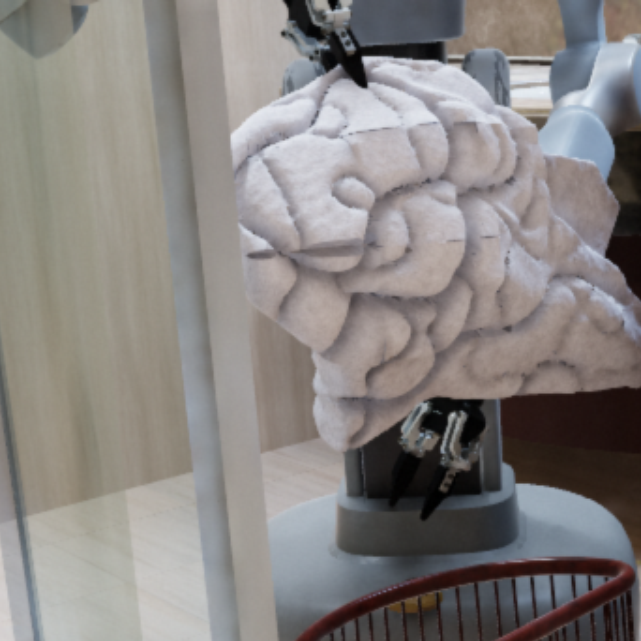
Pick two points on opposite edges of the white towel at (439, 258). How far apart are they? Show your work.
True size ≈ 31.1 cm
Opposite edges: (395, 58), (470, 398)
Size in the image = √((470 − 395)² + (398 − 58)²) = 348 px
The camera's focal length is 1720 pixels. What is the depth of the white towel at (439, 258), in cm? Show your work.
Distance from the camera = focal length × true size / size in the image = 1720 × 31.1 / 348 = 153.7 cm
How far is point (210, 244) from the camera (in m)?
1.238
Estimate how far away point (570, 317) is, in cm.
162.9
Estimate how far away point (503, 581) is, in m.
2.167
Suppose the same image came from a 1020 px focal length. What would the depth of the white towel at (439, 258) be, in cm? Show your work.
Distance from the camera = focal length × true size / size in the image = 1020 × 31.1 / 348 = 91.2 cm
